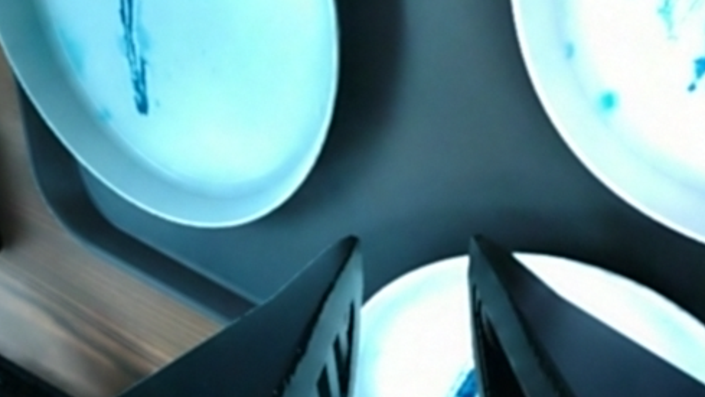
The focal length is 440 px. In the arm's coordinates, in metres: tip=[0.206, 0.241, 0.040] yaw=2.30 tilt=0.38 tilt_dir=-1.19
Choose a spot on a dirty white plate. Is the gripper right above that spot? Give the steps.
Dirty white plate: at (159, 70)
Spot straight below the gripper: (488, 150)
Error right in the picture ≈ -0.159 m
Error up in the picture ≈ 0.024 m
Picture right, in the arm's axes = (cos(yaw), sin(yaw)) = (cos(2.30), sin(2.30)) = (-0.666, 0.746)
Picture up, in the arm's axes = (-sin(yaw), cos(yaw)) = (-0.746, -0.666)
Move = error right * picture right + error up * picture up = -0.159 * (-0.666, 0.746) + 0.024 * (-0.746, -0.666) = (0.088, -0.135) m
Goal = tip + move = (0.206, 0.241) + (0.088, -0.135) = (0.294, 0.106) m
Length of the move = sqrt(0.088^2 + (-0.135)^2) = 0.161 m
Lined up (within 0.02 m)? 0.161 >= 0.02, so no
